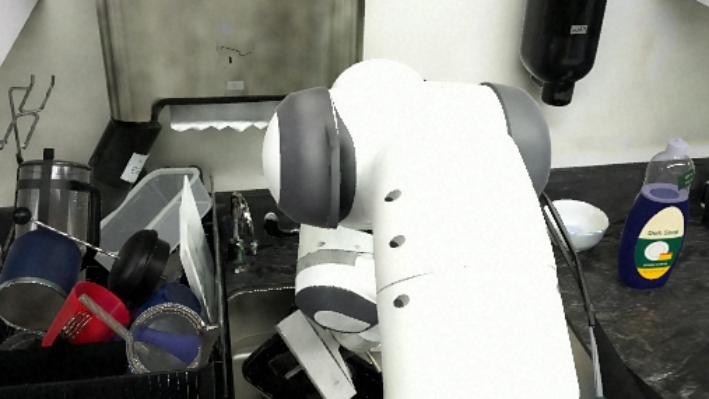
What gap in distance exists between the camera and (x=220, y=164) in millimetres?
1265

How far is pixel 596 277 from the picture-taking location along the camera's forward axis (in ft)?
4.23

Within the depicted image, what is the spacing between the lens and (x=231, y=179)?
1.28 metres

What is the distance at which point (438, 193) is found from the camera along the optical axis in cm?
42.9

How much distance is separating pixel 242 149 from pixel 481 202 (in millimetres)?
877

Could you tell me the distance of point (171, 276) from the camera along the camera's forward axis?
100.7cm

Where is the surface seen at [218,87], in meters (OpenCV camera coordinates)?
(-0.175, -0.145, 0.977)

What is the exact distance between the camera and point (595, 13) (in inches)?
44.79

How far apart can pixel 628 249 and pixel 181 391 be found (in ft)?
2.45

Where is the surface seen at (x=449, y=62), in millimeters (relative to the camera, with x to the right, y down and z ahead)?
(158, -228, 1252)

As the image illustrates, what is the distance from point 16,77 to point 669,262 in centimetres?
106.2

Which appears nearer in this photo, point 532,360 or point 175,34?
point 532,360

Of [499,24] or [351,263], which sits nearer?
[351,263]

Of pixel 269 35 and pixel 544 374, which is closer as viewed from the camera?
pixel 544 374

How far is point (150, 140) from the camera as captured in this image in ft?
3.76

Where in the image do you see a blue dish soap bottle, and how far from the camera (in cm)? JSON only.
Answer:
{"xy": [659, 235], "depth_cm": 120.6}

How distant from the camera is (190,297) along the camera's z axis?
952 mm

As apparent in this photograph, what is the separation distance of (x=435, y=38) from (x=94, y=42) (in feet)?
1.74
